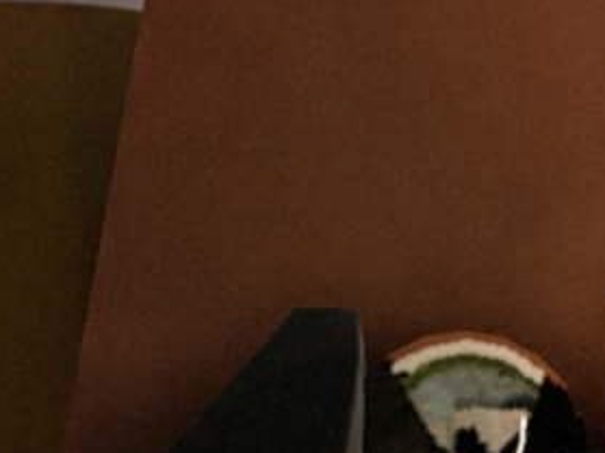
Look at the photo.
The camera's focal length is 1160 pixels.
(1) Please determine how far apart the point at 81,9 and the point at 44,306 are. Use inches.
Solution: ~2.4 inches
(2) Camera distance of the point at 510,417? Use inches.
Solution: ~3.2 inches
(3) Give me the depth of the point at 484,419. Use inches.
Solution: ~3.2 inches
